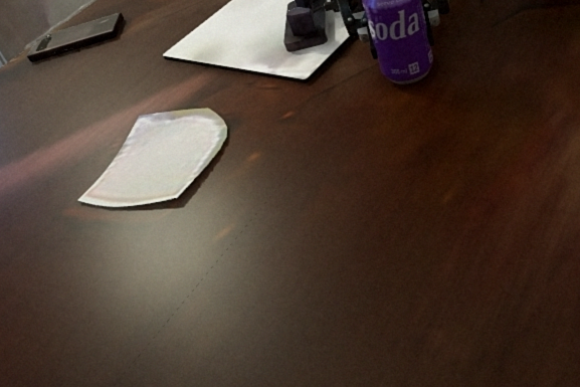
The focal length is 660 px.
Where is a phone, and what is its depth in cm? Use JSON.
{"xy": [46, 43], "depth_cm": 117.4}
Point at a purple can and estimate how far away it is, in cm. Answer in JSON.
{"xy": [409, 49], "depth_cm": 76.1}
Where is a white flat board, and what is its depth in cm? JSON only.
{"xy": [237, 34], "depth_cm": 101.4}
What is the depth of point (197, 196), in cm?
73.4
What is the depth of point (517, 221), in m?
0.58
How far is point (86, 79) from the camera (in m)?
1.05
